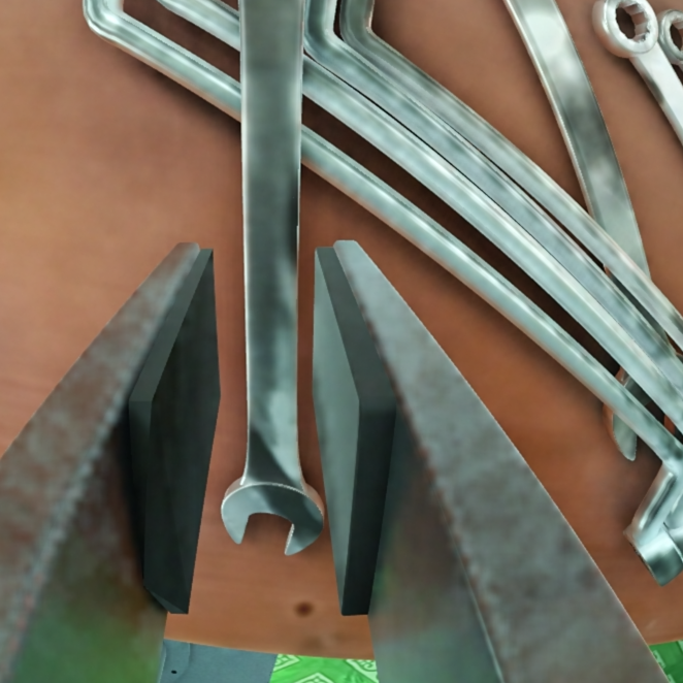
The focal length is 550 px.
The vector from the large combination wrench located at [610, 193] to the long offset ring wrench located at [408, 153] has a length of 5.6 cm.
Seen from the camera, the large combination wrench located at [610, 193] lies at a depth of 11.8 cm.
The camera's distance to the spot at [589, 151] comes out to 11.5 cm.
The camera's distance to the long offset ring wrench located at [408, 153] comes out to 9.9 cm.
